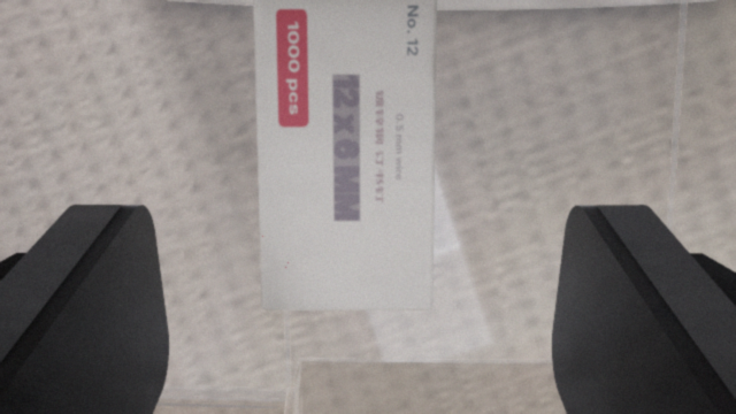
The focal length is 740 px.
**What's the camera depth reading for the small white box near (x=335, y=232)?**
12.7 centimetres

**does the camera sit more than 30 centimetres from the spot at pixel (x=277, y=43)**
no

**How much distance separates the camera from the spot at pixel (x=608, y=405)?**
6.4 centimetres

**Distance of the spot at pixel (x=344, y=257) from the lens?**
12.7 centimetres

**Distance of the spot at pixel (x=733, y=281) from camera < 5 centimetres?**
no

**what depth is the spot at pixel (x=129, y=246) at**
7.0 centimetres

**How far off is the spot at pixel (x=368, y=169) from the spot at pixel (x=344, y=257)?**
1.6 centimetres

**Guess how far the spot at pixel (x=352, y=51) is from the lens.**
12.1 centimetres

